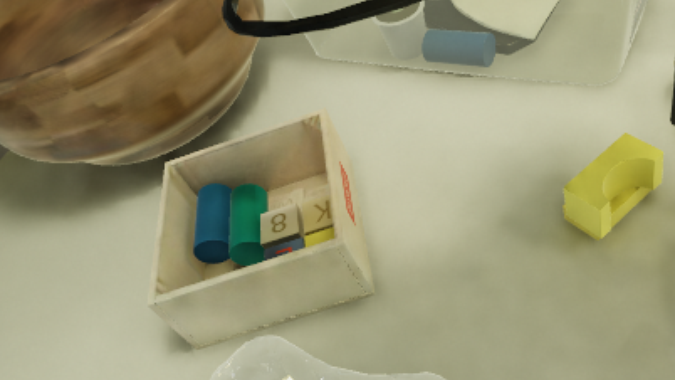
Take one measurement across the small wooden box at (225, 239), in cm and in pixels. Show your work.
Actual span ≈ 14.8 cm
Edges: (153, 262), (359, 198)
Span in the image = √((359 − 153)² + (262 − 198)²) = 216 px
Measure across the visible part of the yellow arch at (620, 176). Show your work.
Actual span ≈ 6.7 cm
Edges: (574, 220), (653, 146)
Span in the image = √((653 − 574)² + (220 − 146)²) = 108 px
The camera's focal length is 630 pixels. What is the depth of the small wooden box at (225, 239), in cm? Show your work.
Depth = focal length × actual span / span in the image = 630 × 14.8 / 216 = 43.2 cm
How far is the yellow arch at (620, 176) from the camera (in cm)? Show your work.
Depth = focal length × actual span / span in the image = 630 × 6.7 / 108 = 39.1 cm
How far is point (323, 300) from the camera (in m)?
0.426
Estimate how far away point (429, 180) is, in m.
0.488
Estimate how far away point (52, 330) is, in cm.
49.2
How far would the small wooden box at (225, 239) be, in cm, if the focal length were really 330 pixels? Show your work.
Depth = focal length × actual span / span in the image = 330 × 14.8 / 216 = 22.6 cm
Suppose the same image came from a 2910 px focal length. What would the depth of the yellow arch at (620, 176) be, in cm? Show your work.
Depth = focal length × actual span / span in the image = 2910 × 6.7 / 108 = 180.5 cm
